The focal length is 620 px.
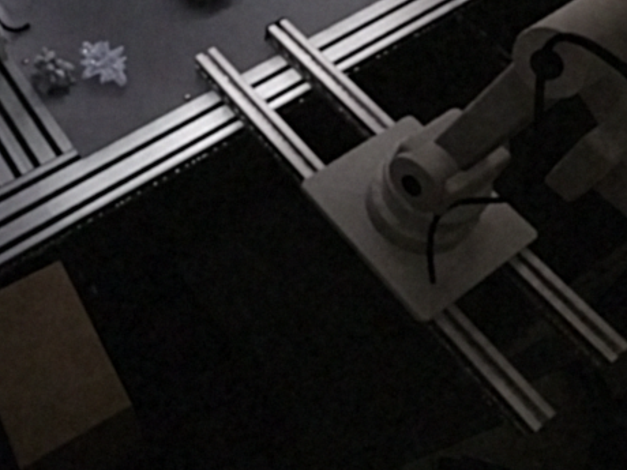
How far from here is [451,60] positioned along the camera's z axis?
1.915 metres

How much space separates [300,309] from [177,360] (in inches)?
23.12

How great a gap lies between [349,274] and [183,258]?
398 millimetres

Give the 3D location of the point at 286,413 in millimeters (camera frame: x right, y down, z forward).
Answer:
(-70, 370, 1380)

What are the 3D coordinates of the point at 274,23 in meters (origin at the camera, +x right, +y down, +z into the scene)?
(-0.054, -0.284, 0.809)

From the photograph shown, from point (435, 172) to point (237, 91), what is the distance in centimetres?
29.5

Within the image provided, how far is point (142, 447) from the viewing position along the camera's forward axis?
0.845 m

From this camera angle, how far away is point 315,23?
2.812 ft

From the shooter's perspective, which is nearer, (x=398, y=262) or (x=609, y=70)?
(x=609, y=70)

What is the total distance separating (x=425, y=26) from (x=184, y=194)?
0.839 meters

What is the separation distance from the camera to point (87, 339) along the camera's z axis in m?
0.632

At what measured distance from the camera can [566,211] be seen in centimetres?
173.8

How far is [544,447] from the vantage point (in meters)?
1.462

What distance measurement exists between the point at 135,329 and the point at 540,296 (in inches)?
21.53

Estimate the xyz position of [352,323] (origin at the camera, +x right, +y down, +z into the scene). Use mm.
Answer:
(73, 194, 1495)

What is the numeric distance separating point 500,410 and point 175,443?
43.7cm

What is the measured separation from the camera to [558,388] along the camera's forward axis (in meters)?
1.524

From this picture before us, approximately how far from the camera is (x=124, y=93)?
75.0cm

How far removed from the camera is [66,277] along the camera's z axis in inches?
25.79
